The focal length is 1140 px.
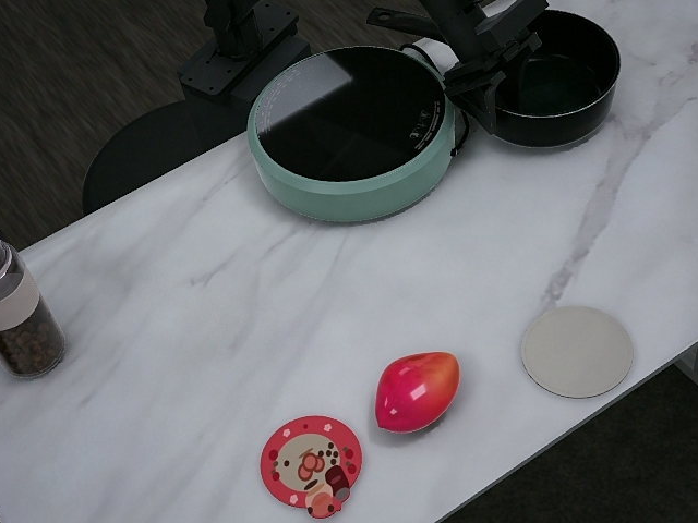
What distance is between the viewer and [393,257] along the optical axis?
54.93 inches

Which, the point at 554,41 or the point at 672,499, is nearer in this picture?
the point at 554,41

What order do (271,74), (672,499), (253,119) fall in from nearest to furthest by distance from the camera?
(253,119)
(271,74)
(672,499)

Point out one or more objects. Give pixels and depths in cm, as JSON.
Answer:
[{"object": "red round coaster", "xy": [301, 477], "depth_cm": 122.0}, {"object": "induction cooker", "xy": [327, 111], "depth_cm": 146.7}]

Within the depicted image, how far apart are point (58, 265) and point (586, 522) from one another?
39.18 inches

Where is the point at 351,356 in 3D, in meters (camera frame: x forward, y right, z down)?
(1.312, 0.003, 0.110)

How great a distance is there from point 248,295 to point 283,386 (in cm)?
14.2

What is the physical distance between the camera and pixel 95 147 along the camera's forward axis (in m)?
2.647

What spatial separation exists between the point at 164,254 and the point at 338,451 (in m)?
0.376

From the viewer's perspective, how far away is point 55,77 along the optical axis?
9.258ft

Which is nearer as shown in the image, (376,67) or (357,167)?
(357,167)

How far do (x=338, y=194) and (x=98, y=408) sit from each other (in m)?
0.378

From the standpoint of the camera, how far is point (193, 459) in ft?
4.121

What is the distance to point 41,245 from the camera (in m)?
1.502

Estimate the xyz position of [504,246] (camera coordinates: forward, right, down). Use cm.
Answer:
(138.3, 18.8, -1.8)

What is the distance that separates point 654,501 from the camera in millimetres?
1924

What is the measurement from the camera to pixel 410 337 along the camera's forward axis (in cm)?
131.9

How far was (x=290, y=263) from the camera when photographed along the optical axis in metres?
1.411
